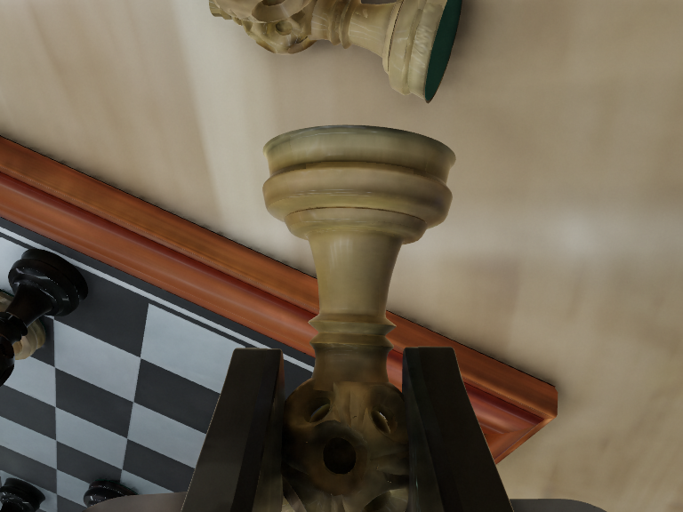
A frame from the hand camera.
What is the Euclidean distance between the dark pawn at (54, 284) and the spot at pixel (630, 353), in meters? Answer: 0.205 m
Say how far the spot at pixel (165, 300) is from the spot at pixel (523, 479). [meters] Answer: 0.177 m
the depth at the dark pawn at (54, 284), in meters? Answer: 0.229 m
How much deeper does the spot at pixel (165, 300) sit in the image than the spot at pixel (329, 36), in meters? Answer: 0.082 m
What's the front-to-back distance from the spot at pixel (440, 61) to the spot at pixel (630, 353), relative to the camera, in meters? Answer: 0.065 m
